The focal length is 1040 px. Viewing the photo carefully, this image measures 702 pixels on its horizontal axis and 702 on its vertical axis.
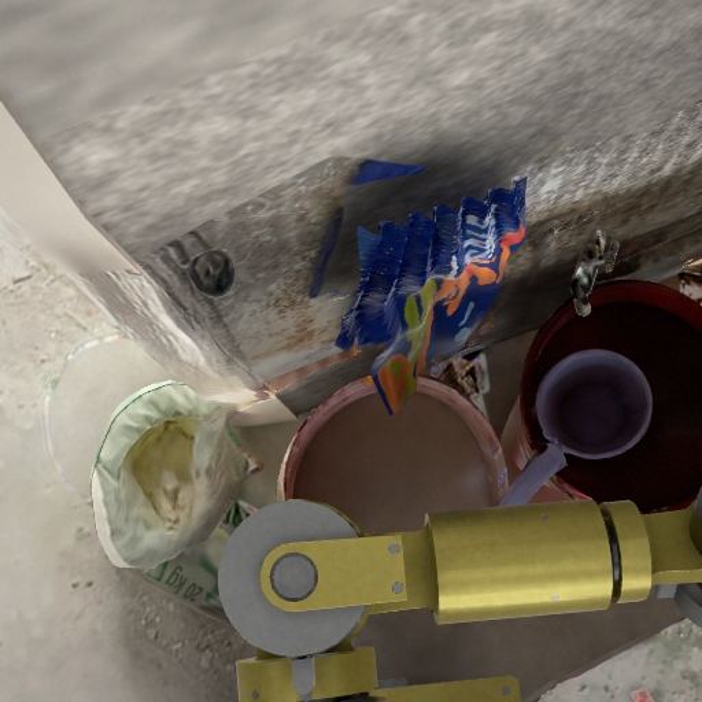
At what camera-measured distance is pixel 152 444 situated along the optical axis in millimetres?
1686

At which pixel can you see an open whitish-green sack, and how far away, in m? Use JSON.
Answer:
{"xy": [144, 492], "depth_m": 1.605}

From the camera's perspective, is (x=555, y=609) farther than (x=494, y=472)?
No

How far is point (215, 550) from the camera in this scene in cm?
168.5

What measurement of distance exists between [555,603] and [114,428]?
94.1cm

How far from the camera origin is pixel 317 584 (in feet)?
2.063

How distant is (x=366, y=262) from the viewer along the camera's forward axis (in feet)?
2.779

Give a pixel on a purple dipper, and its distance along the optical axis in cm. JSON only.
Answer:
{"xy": [584, 388], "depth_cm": 142.0}

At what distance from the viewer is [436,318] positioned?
1229 millimetres

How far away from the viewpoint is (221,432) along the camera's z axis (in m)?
1.663

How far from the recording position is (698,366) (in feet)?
4.719

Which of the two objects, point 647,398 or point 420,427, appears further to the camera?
point 420,427

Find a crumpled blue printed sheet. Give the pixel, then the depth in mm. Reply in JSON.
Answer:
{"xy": [424, 273], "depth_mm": 955}

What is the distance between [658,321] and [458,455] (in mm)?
336

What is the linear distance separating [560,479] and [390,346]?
37.6 cm

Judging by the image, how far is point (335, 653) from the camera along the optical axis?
68.1cm

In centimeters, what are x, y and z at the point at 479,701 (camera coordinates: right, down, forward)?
(17.9, 49.0, 145.6)

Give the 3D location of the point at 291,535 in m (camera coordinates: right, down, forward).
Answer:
(-0.037, 0.113, 0.639)

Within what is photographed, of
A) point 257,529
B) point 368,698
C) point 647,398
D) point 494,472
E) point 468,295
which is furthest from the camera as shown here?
point 494,472

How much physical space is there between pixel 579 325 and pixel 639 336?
0.277 feet
